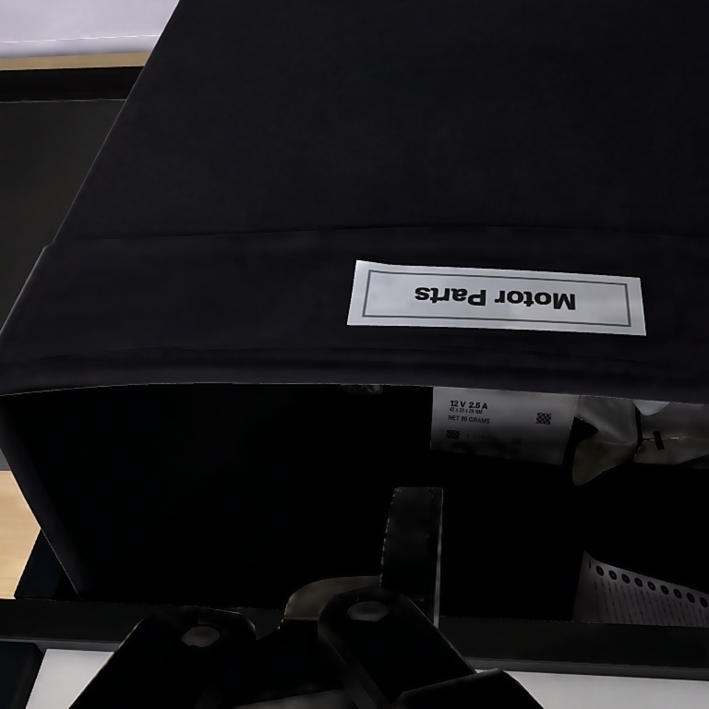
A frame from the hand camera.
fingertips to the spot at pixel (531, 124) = Left: 0.5 cm, up: 5.5 cm, forward: 23.1 cm.
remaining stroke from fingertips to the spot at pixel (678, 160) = 21.1 cm.
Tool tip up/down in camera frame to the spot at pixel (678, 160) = Up.
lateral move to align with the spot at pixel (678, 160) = Right: 4.6 cm.
